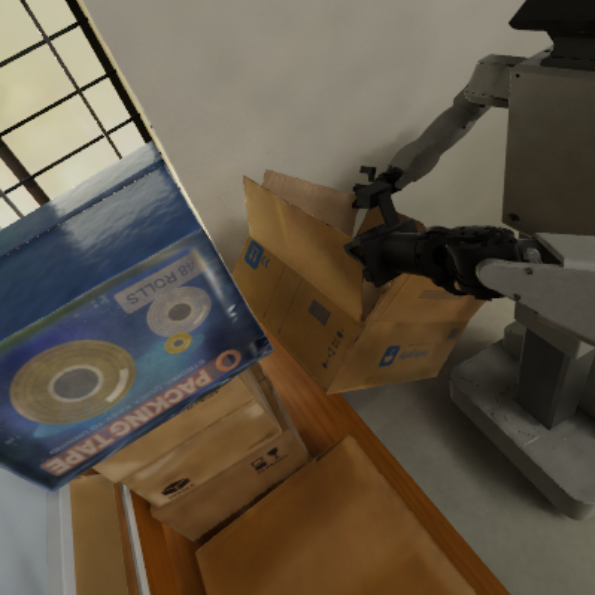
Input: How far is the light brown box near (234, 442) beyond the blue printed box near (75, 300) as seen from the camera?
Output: 0.464 m
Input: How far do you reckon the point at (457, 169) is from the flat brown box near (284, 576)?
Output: 1.782 m
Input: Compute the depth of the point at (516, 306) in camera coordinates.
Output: 1.380 m
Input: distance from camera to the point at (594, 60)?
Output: 0.646 m
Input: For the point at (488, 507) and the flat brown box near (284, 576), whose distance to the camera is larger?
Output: The point at (488, 507)
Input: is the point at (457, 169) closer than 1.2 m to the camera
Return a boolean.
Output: False
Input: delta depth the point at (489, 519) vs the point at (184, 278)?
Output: 1.495 m
